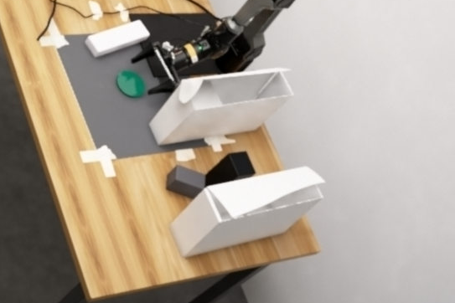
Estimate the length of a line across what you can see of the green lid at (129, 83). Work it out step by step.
True size ~ 8.5 cm
Edges: (119, 73), (141, 95)
Size in the image = sqrt((141 - 119)**2 + (95 - 73)**2) = 31 px
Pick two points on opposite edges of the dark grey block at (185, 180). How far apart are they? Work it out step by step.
True size ~ 7.4 cm
Edges: (180, 194), (190, 169)
Size in the image = sqrt((190 - 180)**2 + (194 - 169)**2) = 27 px
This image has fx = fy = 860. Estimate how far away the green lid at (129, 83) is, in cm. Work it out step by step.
Distance from the camera = focal length * true size / size in the image = 860 * 8.5 / 31 = 235.8 cm
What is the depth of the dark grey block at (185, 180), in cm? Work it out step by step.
Distance from the camera = focal length * true size / size in the image = 860 * 7.4 / 27 = 235.7 cm
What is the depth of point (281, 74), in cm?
237.9
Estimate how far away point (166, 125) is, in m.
2.261
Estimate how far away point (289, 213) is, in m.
2.193
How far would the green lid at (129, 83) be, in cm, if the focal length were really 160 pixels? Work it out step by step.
Distance from the camera = focal length * true size / size in the image = 160 * 8.5 / 31 = 43.9 cm
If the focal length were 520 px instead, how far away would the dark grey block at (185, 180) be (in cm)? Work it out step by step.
Distance from the camera = focal length * true size / size in the image = 520 * 7.4 / 27 = 142.5 cm
